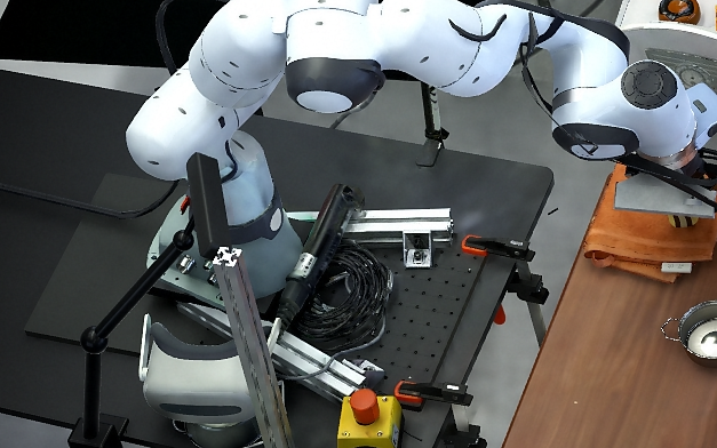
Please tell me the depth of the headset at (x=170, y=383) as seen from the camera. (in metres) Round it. 4.3
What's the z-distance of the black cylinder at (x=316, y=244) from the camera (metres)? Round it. 4.4
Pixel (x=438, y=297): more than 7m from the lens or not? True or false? false
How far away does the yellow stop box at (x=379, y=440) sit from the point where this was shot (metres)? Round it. 4.2
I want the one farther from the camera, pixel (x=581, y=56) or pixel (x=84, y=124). pixel (x=84, y=124)
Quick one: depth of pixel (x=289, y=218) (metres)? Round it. 4.5
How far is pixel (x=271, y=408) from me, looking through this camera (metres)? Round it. 4.1
